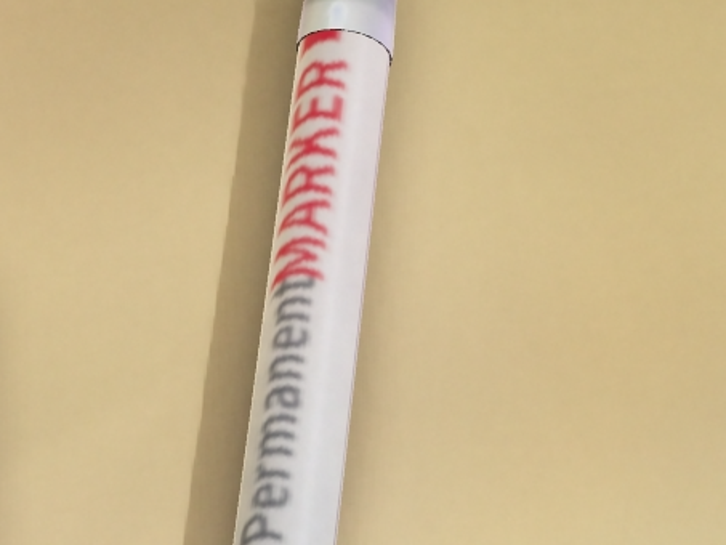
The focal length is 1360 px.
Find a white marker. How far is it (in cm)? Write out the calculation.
Pixel: (340, 79)
Opposite edges: (258, 358), (355, 371)
Size in pixels = sqrt((355 - 258)^2 + (371 - 358)^2) = 98 px
Actual size ≈ 1.5 cm
Depth = focal length * actual size / size in pixels = 1360 * 1.5 / 98 = 20.8 cm
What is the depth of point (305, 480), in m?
0.199
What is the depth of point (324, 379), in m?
0.204
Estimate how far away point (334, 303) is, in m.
0.208
